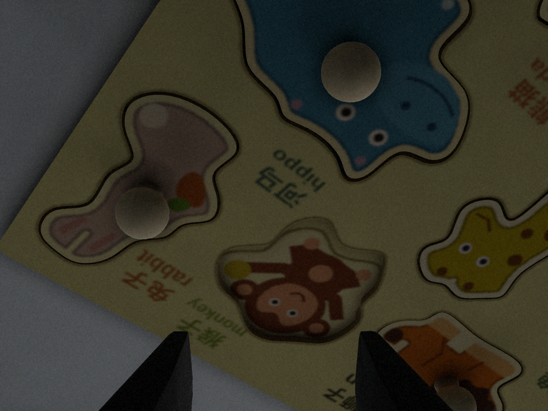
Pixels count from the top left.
Operator: Report the depth value at the spot at pixel <10, 169>. Answer in a sentence.
Robot: It's about 156 mm away.
Operator: Of the two, the spot at pixel <280, 298> and the spot at pixel <67, 7>, which is closest to the camera? Tell me briefly.
Robot: The spot at pixel <67, 7>, by the look of it.
Operator: camera to the spot at pixel <234, 303> distance pls
Answer in a sentence.
Robot: The spot at pixel <234, 303> sits about 173 mm away.
Operator: I'd like to know the distance between the spot at pixel <67, 7> and the spot at pixel <280, 298>. Tell me briefly.
Robot: approx 93 mm
Operator: Could you estimate how far the spot at pixel <193, 186> is from the camera? Answer in a sentence.
Robot: It's 153 mm away.
